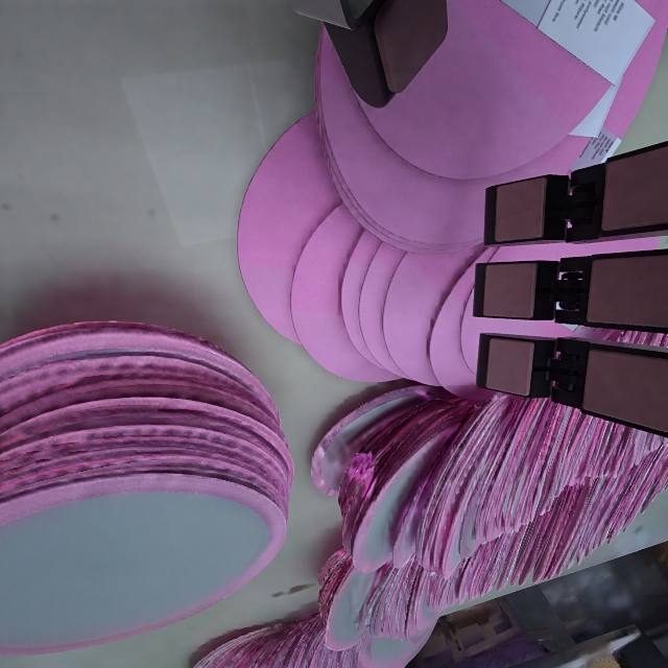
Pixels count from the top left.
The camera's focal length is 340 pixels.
- Where along the depth axis is point x=416, y=469, counting from the camera?
A. 17.9 inches B. 10.7 inches
- B.
- Which is the far one, point x=346, y=520 or point x=60, y=348?
A. point x=346, y=520 B. point x=60, y=348
- A.
- Along the viewing direction, how far away is point x=110, y=343?
A. 5.9 inches B. 10.1 inches
- A.
- Next: point x=394, y=212 or point x=419, y=285, which is closer to the camera?
A. point x=394, y=212 B. point x=419, y=285
- A.
- how far point x=346, y=520 from point x=60, y=348
A. 8.8 inches B. 5.4 inches C. 2.1 inches D. 3.4 inches
- A.
